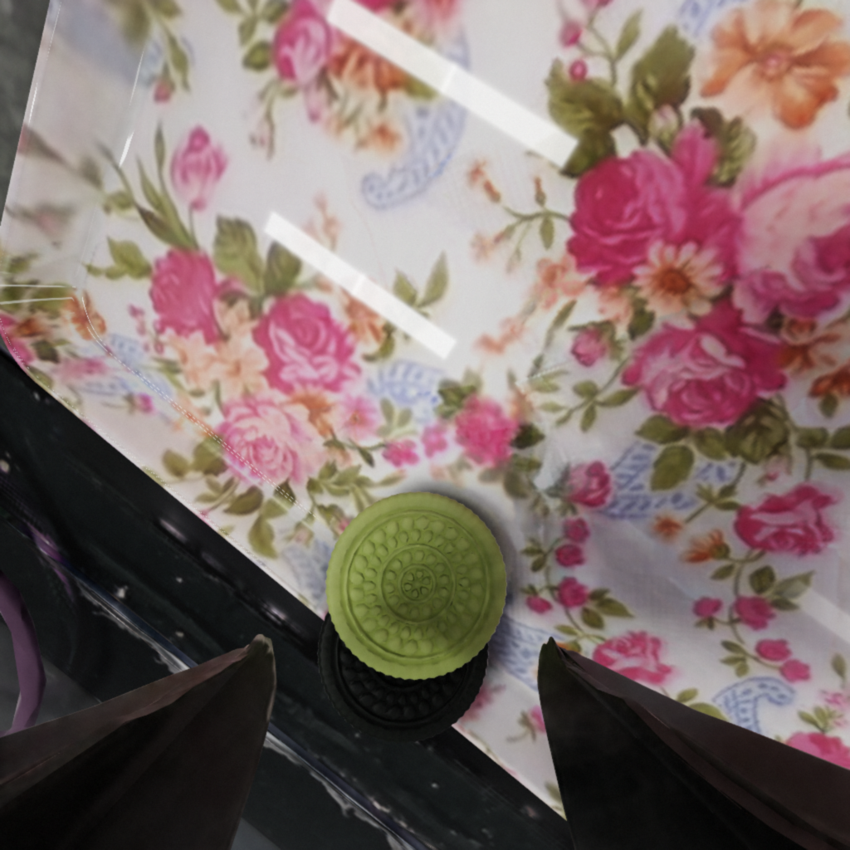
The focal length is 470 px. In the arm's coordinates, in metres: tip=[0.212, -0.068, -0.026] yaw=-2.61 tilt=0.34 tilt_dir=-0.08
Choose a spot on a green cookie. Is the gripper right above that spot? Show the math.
Green cookie: pixel (444, 593)
Where the gripper would land: (451, 526)
Error right in the picture ~ 0.000 m
Error up in the picture ~ -0.014 m
Picture right, in the arm's axes = (cos(yaw), sin(yaw)) = (cos(-2.61), sin(-2.61)) = (-0.862, -0.507)
Picture up, in the arm's axes = (-sin(yaw), cos(yaw)) = (0.507, -0.862)
Move = error right * picture right + error up * picture up = 0.000 * (-0.862, -0.507) + (-0.014) * (0.507, -0.862) = (-0.007, 0.012) m
New position = tip + move = (0.212, -0.068) + (-0.007, 0.012) = (0.205, -0.056) m
Distance to move = sqrt((-0.007)**2 + 0.012**2) = 0.014 m
Lined up (within 0.02 m)? 0.014 < 0.02, so yes
